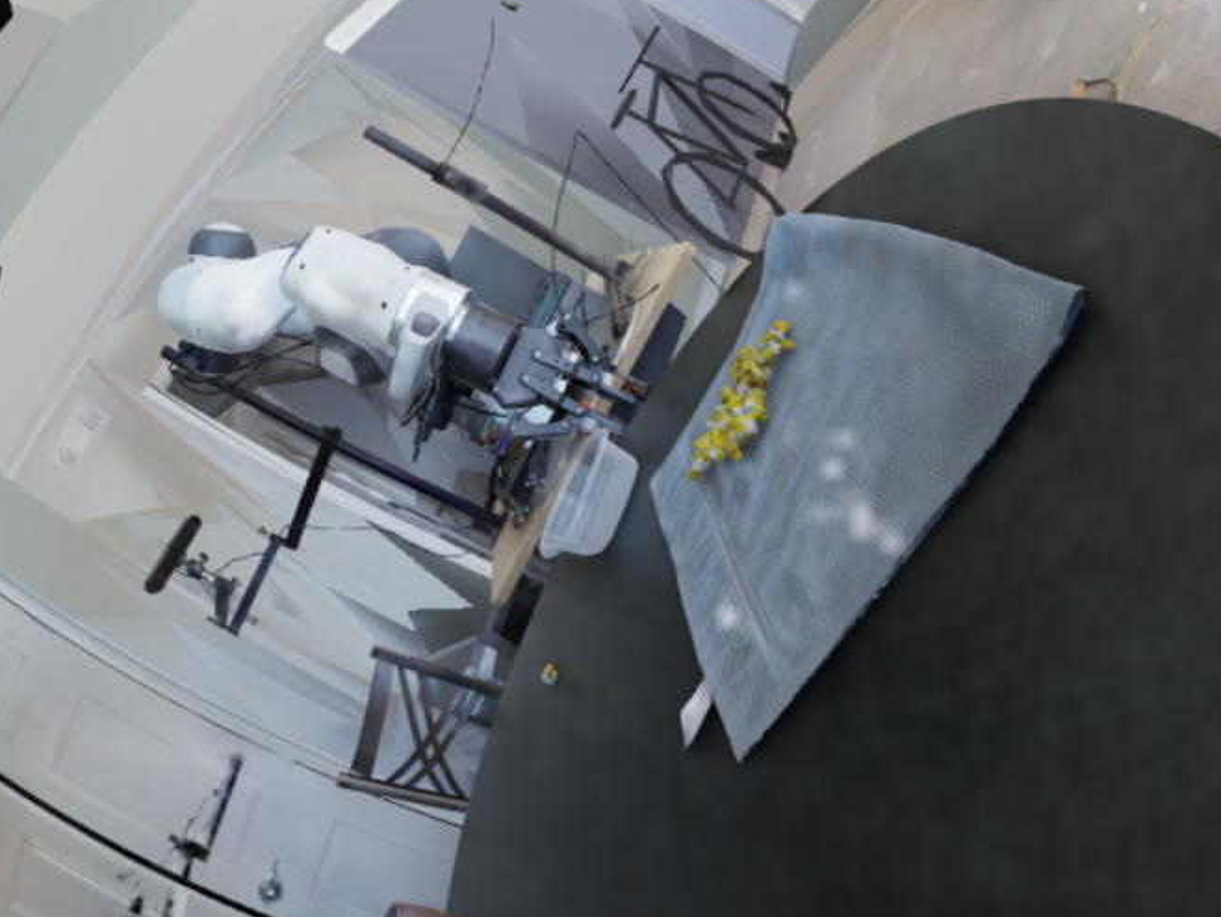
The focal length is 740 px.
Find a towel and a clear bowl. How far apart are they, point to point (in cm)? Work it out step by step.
Towel: at (873, 416), depth ≈ 45.7 cm
Clear bowl: at (607, 494), depth ≈ 84.3 cm
Gap in the image plane ≈ 22.8 cm
Depth gap = 84.3 - 45.7 = 38.6 cm
Total distance = √(gap in the image plane² + depth gap²) = √(22.8² + 38.6²) = 44.8 cm
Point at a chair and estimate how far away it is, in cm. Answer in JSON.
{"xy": [386, 663], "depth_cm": 165.7}
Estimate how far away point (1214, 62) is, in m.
1.185
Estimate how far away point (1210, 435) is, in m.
0.229
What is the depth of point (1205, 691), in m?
0.185
